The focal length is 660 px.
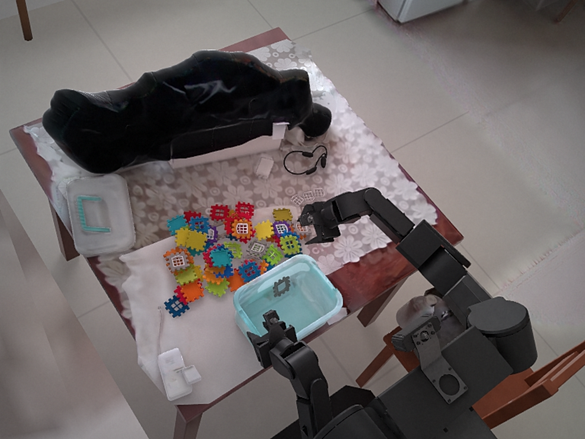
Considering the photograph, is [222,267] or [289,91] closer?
[222,267]

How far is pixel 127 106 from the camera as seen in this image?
5.898 ft

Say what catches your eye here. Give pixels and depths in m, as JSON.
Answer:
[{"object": "clear plastic lid", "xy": [99, 228], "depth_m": 1.788}, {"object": "white power strip", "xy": [174, 361], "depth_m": 1.626}, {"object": "blue waffle block", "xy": [181, 310], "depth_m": 1.727}]

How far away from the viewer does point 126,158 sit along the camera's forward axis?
72.55 inches

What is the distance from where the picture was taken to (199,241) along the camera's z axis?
1.805 m

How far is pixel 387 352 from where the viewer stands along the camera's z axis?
2168 mm

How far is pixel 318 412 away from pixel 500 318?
1.425 ft

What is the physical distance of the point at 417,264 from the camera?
5.451 feet

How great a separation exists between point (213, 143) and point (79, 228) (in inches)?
17.44

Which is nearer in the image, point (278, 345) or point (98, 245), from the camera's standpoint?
point (278, 345)

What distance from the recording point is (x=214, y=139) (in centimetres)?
189.4

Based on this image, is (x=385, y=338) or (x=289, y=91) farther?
(x=385, y=338)

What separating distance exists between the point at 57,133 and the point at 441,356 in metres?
1.202

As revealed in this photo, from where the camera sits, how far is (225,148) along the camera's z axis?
6.235 feet

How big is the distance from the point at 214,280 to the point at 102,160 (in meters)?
0.466

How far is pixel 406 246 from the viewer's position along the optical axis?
1660 mm

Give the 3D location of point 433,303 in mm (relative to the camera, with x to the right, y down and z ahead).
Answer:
(431, 257, 2002)

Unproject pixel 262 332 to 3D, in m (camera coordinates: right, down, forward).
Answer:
(-0.080, 0.300, 1.738)
